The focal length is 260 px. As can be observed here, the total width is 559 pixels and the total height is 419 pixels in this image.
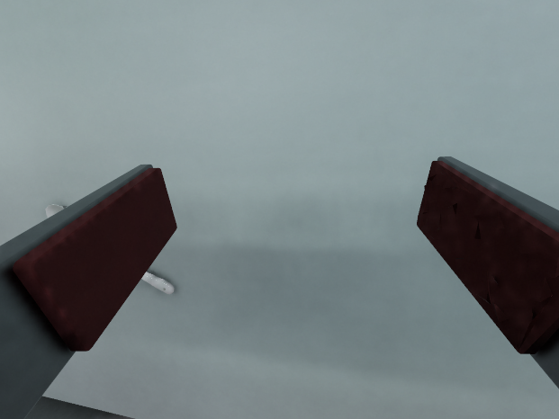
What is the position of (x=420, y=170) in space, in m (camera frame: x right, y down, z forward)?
(0.079, -0.022, 0.140)

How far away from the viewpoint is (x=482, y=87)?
12.3 centimetres

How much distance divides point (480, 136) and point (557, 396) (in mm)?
168

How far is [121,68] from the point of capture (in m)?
0.170

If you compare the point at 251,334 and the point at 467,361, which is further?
the point at 251,334

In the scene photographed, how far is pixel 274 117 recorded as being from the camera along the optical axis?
0.153m

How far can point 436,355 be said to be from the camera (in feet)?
0.550

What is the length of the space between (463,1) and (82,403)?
1.561ft

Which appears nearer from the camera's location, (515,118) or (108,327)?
(515,118)

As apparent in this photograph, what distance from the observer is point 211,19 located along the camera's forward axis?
0.147 meters

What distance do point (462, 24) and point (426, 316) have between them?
161 millimetres

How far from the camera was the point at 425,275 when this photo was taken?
15.5 cm

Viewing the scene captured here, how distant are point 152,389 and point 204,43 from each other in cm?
30.6

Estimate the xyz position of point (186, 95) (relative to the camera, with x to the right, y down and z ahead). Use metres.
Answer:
(-0.059, -0.073, 0.163)

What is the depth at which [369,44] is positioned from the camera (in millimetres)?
130

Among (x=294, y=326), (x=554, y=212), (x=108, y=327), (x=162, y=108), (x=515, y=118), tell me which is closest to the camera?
(x=554, y=212)

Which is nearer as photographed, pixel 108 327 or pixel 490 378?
pixel 490 378

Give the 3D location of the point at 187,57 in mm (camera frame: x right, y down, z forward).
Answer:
(-56, -93, 157)

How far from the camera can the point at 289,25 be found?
0.452 feet

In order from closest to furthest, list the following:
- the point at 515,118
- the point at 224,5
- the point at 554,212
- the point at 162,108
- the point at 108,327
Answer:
1. the point at 554,212
2. the point at 515,118
3. the point at 224,5
4. the point at 162,108
5. the point at 108,327

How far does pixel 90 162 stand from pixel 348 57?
197mm

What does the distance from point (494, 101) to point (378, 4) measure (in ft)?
0.244

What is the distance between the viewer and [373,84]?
135 millimetres
